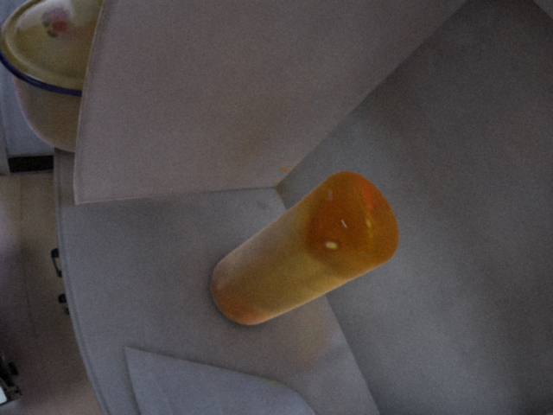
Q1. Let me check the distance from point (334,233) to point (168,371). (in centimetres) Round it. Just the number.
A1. 19

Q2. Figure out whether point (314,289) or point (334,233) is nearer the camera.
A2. point (334,233)

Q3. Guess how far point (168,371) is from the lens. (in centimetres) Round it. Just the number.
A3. 21

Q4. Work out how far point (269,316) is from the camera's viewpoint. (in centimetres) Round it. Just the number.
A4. 25

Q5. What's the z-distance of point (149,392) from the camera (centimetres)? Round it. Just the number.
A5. 19

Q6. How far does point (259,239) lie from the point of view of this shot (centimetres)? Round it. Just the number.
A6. 23

